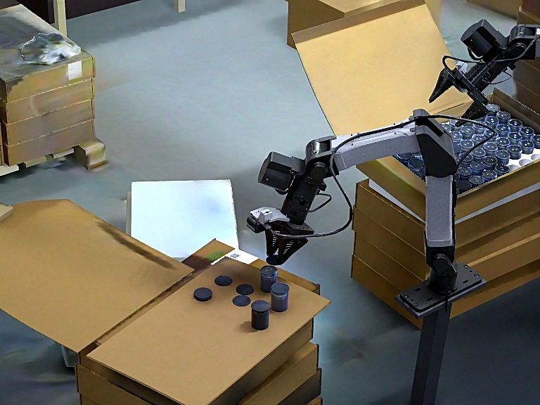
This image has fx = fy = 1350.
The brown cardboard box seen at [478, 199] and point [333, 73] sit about 0.54 metres from each other.
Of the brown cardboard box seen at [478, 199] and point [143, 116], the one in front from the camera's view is the brown cardboard box seen at [478, 199].
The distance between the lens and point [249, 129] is 4.44 metres.
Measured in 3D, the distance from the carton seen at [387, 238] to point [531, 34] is 0.68 metres.
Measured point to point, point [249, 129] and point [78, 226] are 1.40 metres apart.
